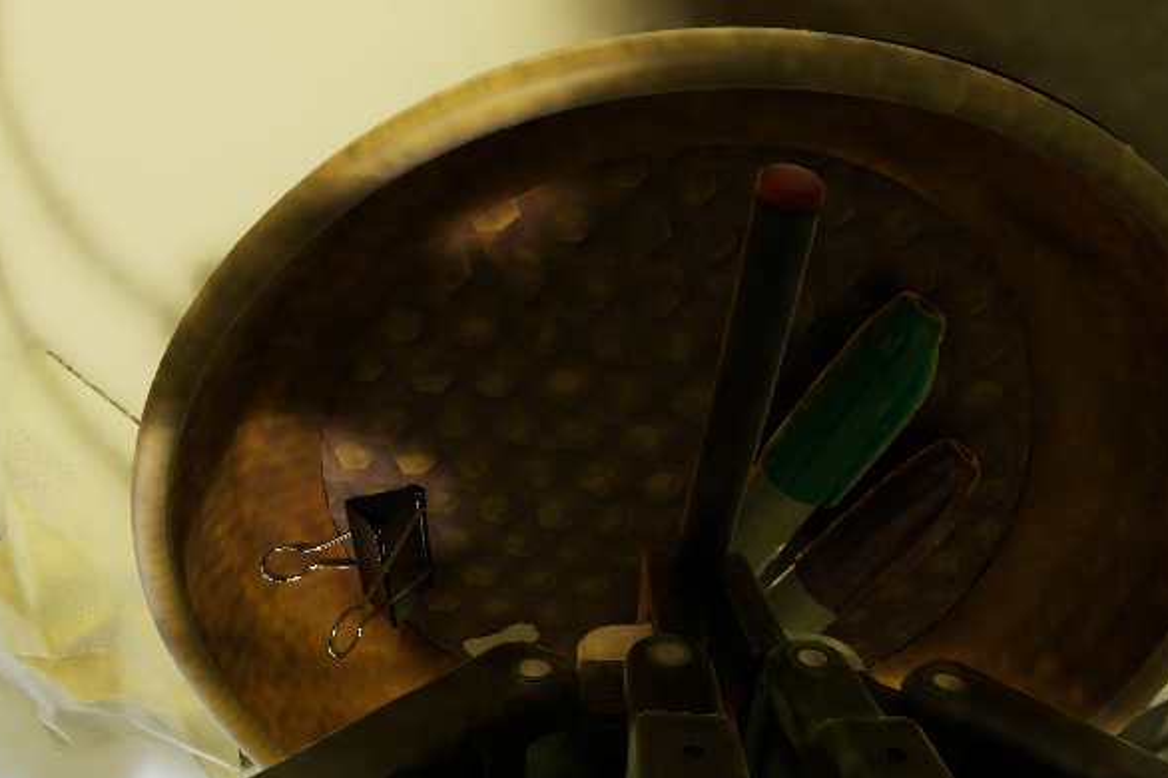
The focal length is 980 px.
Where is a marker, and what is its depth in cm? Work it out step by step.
Pixel: (800, 603)
Opposite edges: (851, 508), (904, 573)
Size in the image = √((904 − 851)² + (573 − 508)²) = 84 px
Real size ≈ 2.0 cm
Distance from the camera = focal length × real size / size in the image = 980 × 2.0 / 84 = 23.3 cm
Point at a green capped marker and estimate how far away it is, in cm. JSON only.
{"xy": [885, 360], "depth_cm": 18.9}
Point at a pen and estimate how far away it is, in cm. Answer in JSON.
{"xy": [786, 226], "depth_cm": 11.5}
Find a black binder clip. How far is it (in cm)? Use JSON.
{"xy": [387, 549], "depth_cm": 22.8}
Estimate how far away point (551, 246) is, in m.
0.193
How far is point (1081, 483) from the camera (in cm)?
22.5
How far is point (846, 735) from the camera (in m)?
0.103
